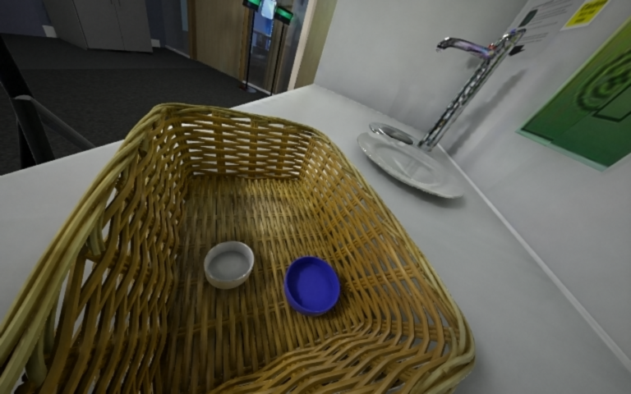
Distance of the blue cap at x=319, y=281 from the lens? -> Depth: 14.5 cm.
Distance of the white plate at x=410, y=173 from the lens? -> Depth: 38.1 cm.
Distance of the white cap at x=231, y=260 from the lens? -> Depth: 13.5 cm.
Distance of the wicker basket at x=41, y=362 from the lens? -> Depth: 4.7 cm.
